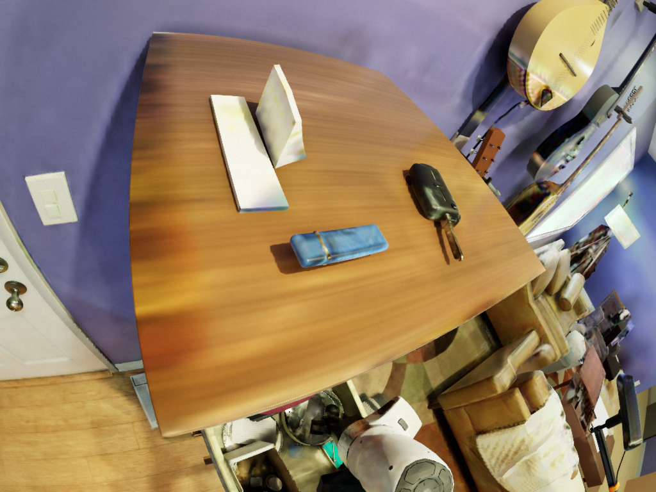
Input: Quick one: point (267, 32) or the guitar @ (494, 139), which is farther out from the camera?
Output: the guitar @ (494, 139)
Input: does point (430, 109) exceed 100 centimetres in distance from the camera
(yes/no)
Output: no
Input: Now find how far the small white card @ (286, 145) is from the black flip key @ (444, 209). In centimetres, please.
Output: 12.5 centimetres
Input: Is the blue lighter @ (353, 237) farther from the camera than the black flip key @ (444, 209), or is it the other way around?
Output: the black flip key
Input: Looking at this photo, is point (474, 467) or the small white card @ (286, 145) farther from where the picture was taken?
Output: point (474, 467)
Input: Camera distance of the white stationery @ (258, 194) (centimetres)?
Output: 16.1 centimetres
Input: depth of point (396, 42)
In centimetres, please.
Output: 41.5 centimetres
